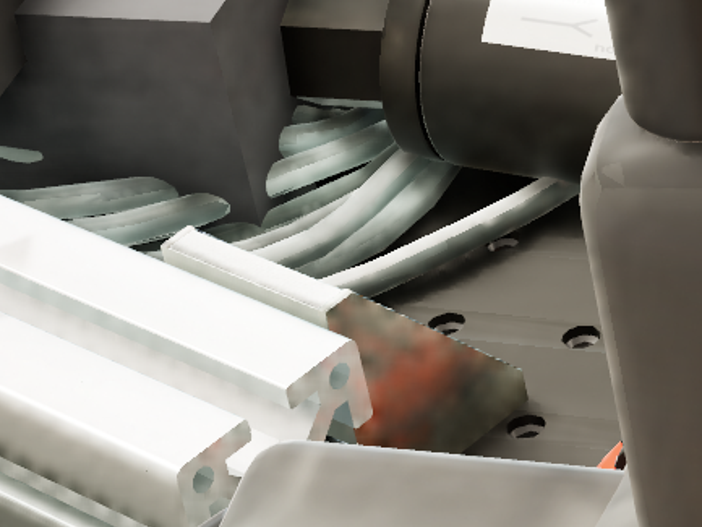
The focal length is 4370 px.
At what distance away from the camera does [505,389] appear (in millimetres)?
728

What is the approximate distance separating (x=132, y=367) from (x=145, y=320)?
1.3 cm

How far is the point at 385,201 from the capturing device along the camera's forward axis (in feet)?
2.559

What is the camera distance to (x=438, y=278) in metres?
0.769

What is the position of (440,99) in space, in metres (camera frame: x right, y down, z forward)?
(0.016, -0.029, 0.770)

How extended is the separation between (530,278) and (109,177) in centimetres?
8.1

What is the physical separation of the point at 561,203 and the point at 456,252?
0.024 meters

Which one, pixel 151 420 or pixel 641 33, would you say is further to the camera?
pixel 151 420

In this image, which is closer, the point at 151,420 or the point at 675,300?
the point at 675,300

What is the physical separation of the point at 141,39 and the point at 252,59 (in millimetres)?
21

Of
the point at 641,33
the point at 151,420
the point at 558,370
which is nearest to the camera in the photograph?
the point at 641,33

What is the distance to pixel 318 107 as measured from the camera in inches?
31.52

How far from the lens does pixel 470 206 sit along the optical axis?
2.577ft

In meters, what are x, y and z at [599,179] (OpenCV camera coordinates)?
(0.023, -0.008, 0.399)

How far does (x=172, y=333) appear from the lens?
69.8cm

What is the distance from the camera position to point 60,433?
0.687 m

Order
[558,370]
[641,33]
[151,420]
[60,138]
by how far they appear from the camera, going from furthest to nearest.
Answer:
1. [60,138]
2. [558,370]
3. [151,420]
4. [641,33]

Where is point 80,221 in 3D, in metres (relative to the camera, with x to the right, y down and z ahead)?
(-0.048, -0.008, 0.781)

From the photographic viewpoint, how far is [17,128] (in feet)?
2.586

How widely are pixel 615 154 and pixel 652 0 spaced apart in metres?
0.018

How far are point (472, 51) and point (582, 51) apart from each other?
0.069 ft

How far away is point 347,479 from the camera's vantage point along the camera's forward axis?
45.4cm

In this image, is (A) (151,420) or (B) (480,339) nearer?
(A) (151,420)
